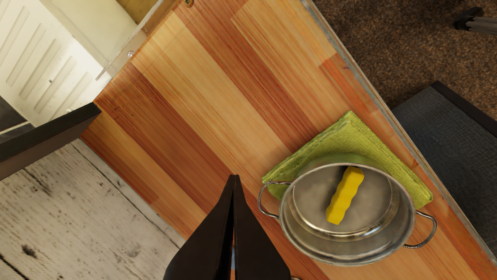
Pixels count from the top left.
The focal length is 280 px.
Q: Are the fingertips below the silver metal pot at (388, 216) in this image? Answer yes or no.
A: no
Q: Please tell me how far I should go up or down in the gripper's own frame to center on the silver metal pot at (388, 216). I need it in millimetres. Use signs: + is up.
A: -59
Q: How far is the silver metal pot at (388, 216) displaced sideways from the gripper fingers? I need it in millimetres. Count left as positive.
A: -126
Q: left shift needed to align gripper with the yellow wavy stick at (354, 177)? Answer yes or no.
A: no
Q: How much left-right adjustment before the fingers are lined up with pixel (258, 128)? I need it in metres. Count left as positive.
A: -0.017
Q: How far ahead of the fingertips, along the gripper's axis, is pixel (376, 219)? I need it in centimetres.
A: 4.0
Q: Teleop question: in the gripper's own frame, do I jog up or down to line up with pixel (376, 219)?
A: down
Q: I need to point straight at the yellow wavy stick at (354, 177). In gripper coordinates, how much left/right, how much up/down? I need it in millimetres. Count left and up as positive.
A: [-89, -18]
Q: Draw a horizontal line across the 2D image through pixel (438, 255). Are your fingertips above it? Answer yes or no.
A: yes
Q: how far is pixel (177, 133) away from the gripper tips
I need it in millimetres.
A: 106
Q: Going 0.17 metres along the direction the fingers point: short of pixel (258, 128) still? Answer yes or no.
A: no
